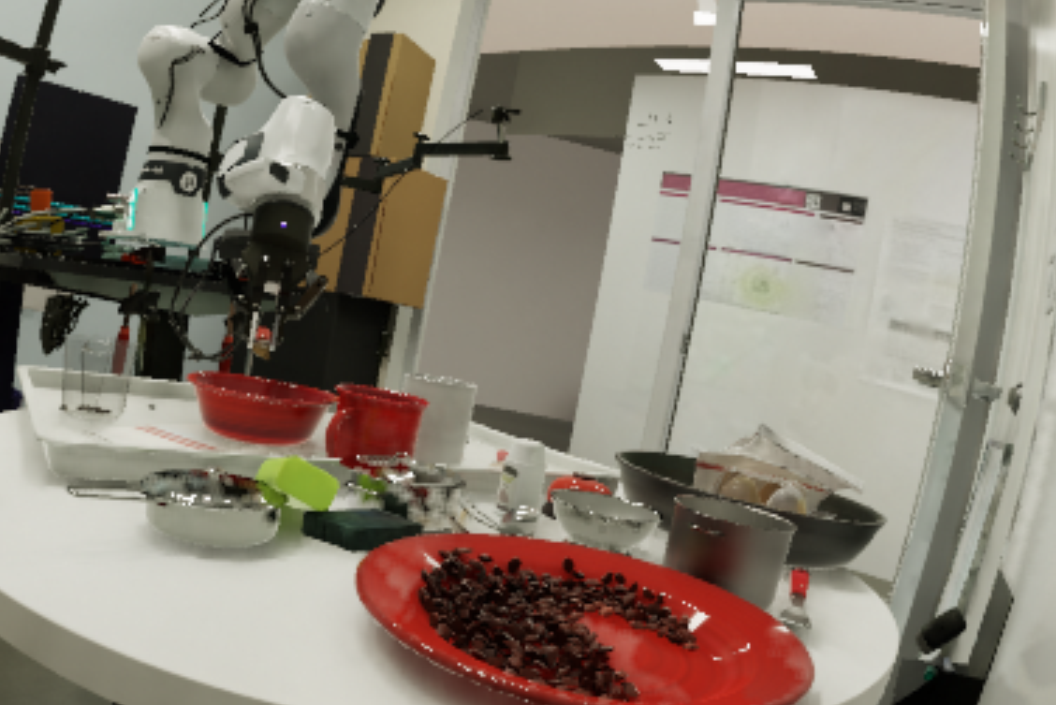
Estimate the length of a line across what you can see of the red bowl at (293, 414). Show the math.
Real span: about 12.7 cm
Opposite edges: (197, 401), (319, 421)
Apparent span = sqrt((319 - 197)^2 + (421 - 401)^2) = 124 px
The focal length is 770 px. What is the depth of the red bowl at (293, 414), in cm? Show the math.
Depth = focal length * real span / apparent span = 770 * 12.7 / 124 = 78.9 cm
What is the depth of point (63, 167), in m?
1.47
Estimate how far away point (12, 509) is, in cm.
43.8
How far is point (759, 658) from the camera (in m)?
0.40
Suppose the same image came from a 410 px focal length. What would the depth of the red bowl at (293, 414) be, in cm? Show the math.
Depth = focal length * real span / apparent span = 410 * 12.7 / 124 = 42.0 cm
